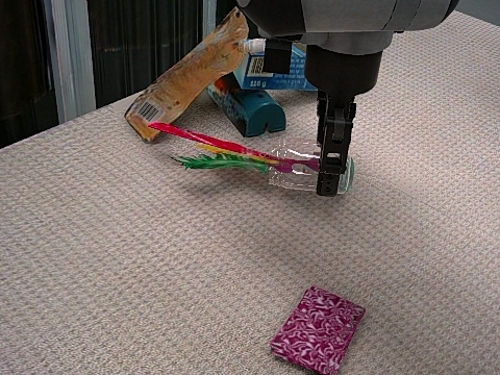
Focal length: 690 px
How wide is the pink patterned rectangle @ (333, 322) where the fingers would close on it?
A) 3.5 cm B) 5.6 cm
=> B)
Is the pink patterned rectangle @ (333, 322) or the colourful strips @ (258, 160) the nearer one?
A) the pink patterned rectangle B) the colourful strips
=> A)
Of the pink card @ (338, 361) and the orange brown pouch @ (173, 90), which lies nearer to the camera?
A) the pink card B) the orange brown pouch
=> A)
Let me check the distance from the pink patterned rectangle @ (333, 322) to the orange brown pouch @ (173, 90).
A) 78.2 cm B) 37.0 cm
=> B)
